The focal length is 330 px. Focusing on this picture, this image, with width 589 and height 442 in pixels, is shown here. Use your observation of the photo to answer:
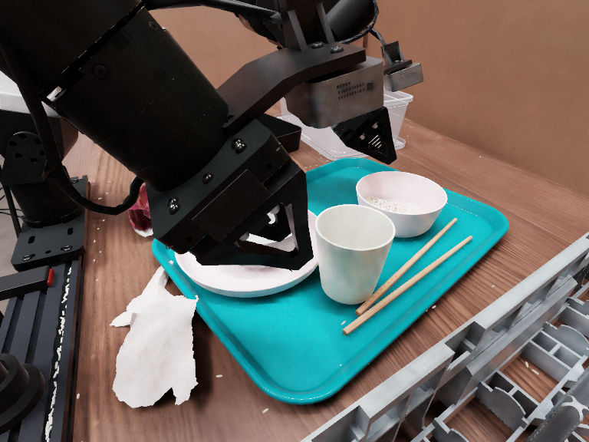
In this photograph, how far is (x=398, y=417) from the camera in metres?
0.197

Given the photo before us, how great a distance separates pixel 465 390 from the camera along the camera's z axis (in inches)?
9.41

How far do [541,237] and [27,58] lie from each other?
55.3 centimetres

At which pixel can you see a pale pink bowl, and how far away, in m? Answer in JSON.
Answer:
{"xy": [416, 188], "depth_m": 0.492}

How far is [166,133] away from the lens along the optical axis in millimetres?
135

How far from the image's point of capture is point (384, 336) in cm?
30.3

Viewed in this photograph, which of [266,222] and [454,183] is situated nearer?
[266,222]

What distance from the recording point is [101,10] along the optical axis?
110 millimetres

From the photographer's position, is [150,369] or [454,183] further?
[454,183]

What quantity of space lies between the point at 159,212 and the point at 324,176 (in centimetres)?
46.5

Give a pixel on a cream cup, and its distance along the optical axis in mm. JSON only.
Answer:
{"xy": [351, 235], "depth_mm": 367}

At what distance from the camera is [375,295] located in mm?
350

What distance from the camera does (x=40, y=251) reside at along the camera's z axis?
377 millimetres

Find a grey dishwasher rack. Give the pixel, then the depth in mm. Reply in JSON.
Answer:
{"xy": [552, 285], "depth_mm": 262}

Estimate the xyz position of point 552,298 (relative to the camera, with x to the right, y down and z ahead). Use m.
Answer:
(0.217, 0.065, 0.279)

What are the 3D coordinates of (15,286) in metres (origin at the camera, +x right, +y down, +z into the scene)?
(-0.280, 0.066, 0.334)

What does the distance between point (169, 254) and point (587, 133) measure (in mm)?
656

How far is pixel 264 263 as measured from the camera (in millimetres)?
199

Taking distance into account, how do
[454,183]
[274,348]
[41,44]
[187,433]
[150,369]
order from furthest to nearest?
[454,183] > [274,348] > [150,369] > [187,433] > [41,44]

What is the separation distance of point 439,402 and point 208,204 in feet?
0.841

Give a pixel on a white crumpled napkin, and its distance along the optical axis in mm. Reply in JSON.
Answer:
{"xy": [159, 313], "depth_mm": 315}
